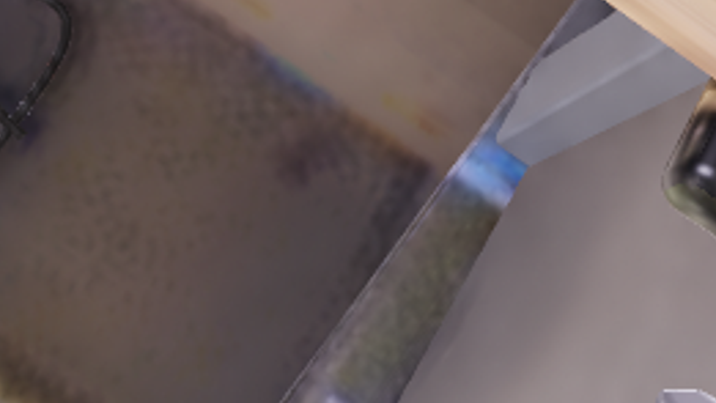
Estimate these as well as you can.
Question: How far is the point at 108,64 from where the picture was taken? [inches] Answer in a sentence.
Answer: The camera is separated from the point at 108,64 by 49.3 inches.

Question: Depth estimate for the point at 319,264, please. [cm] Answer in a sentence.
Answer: From where the picture was taken, the point at 319,264 is about 127.8 centimeters away.

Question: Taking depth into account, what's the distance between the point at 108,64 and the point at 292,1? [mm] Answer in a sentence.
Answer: Measured point to point, the point at 108,64 and the point at 292,1 are 154 millimeters apart.

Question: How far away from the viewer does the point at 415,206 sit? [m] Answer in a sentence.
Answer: Looking through the camera, the point at 415,206 is about 1.316 meters away.

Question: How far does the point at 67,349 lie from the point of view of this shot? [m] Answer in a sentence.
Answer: From the viewpoint of this photo, the point at 67,349 is 1.195 meters away.

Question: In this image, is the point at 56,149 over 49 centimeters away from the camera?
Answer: Yes

